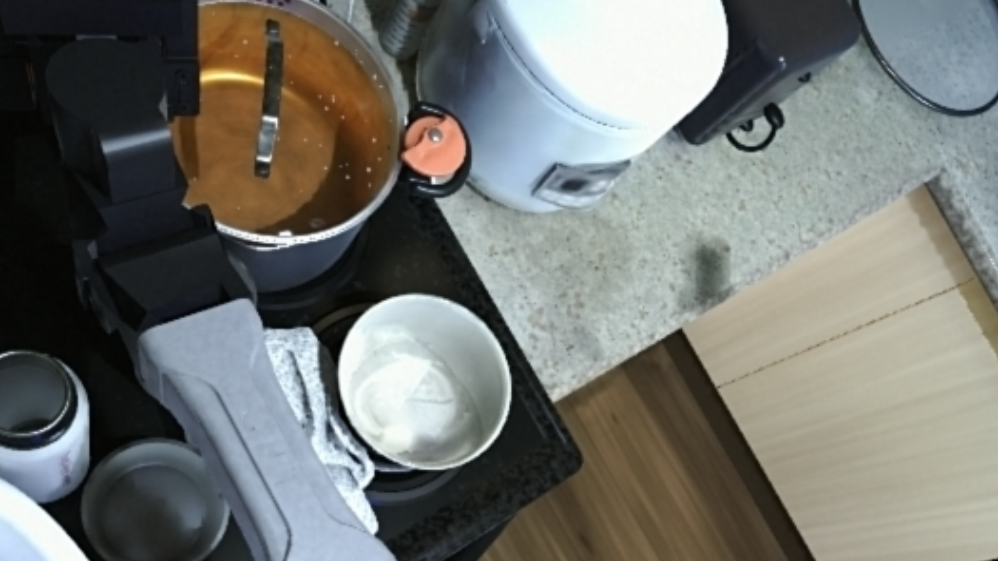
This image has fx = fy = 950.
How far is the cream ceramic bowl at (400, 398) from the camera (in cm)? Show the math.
Actual span: about 15.7 cm
Edge pixels: (359, 317), (488, 446)
Span in pixels = sqrt((488 - 359)^2 + (446 - 317)^2) = 182 px
Distance = focal length * actual span / span in pixels = 950 * 15.7 / 182 = 82.0 cm
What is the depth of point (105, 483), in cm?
77.4
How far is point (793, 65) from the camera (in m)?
1.021
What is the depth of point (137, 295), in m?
0.513
